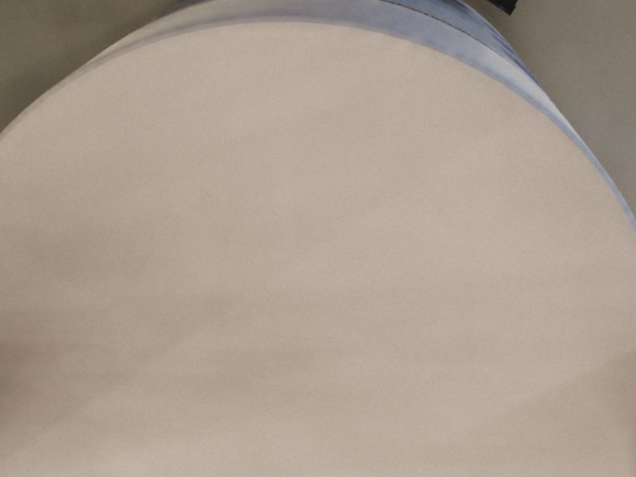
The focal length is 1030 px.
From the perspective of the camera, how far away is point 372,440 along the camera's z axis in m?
0.141

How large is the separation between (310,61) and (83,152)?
30 mm

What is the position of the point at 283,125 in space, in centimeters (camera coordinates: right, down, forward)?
(-0.4, -1.4, 12.6)

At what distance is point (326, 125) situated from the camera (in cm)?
12.6

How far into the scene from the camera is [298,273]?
13.3 centimetres

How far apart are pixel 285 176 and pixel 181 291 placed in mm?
21

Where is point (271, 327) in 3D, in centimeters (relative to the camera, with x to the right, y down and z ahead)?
(-0.6, 1.2, 13.6)

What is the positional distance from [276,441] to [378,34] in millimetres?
57

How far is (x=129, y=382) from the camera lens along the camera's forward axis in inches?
5.49

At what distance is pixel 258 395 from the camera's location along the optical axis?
139 mm

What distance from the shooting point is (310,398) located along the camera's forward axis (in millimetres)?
139

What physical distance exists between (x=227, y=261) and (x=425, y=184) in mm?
27

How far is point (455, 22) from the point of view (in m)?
0.154

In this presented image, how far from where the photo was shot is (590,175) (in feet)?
0.415

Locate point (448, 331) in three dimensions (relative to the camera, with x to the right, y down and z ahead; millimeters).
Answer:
(17, 12, 135)

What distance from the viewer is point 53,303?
0.136 meters
